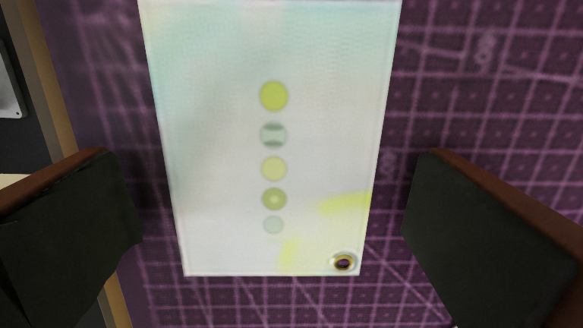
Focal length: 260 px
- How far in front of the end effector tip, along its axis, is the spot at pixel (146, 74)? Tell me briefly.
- 0.009 m in the pointing direction.
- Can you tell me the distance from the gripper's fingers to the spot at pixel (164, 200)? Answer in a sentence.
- I estimate 0.034 m.
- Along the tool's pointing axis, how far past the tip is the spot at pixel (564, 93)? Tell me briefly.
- Around 0.009 m forward.
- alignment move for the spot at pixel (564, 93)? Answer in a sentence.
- I'd say 0.076 m to the right and 0.024 m up.
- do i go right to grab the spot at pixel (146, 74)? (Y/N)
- N
